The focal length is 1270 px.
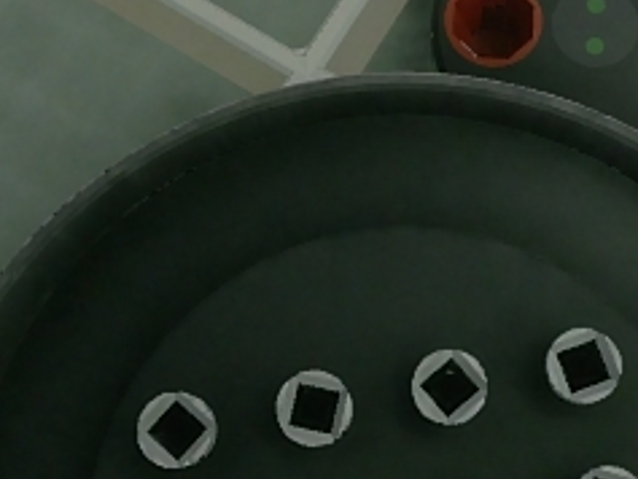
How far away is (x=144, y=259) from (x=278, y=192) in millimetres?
18

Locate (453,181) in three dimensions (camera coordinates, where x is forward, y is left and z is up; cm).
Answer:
(15.1, -1.6, 0.7)

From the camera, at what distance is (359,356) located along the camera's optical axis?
144 mm

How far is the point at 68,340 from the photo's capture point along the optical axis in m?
0.151

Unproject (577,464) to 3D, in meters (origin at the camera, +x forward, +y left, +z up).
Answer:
(0.139, -0.029, -0.025)

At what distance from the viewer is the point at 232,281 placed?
0.480ft

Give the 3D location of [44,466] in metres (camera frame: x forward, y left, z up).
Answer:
(0.149, 0.031, -0.026)

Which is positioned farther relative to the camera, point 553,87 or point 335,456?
point 553,87

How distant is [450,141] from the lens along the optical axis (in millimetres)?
152

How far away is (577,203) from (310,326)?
0.035m

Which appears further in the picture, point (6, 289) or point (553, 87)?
point (553, 87)

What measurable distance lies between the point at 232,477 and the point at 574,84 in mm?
70

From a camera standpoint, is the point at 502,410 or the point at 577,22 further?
the point at 577,22

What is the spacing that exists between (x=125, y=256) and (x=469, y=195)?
0.137ft

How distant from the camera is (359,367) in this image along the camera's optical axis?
0.143m

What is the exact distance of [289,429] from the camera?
137 mm

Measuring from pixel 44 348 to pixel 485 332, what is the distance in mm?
52

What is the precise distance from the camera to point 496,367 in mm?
142

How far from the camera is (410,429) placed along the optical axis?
0.142 meters

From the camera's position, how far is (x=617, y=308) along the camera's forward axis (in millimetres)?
147
